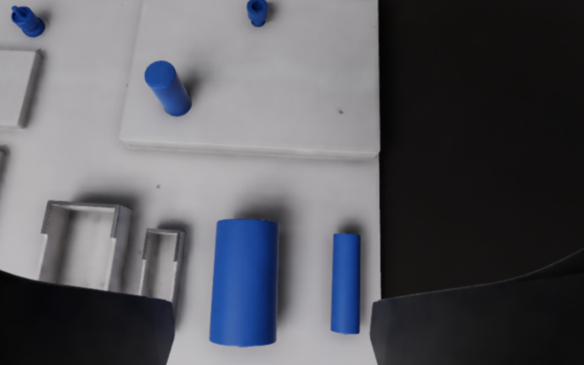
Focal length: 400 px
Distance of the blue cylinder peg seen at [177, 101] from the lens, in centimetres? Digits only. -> 21.5
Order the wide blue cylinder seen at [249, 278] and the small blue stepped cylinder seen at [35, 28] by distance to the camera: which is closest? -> wide blue cylinder
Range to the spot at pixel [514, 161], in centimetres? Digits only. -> 25.1
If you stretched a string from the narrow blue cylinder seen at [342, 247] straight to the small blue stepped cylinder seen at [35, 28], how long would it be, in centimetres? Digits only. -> 23.7
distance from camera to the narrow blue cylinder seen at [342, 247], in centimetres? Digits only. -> 21.7
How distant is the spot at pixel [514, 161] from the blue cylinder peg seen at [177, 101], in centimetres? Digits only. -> 20.4
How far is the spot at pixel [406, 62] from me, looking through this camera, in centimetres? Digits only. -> 26.3
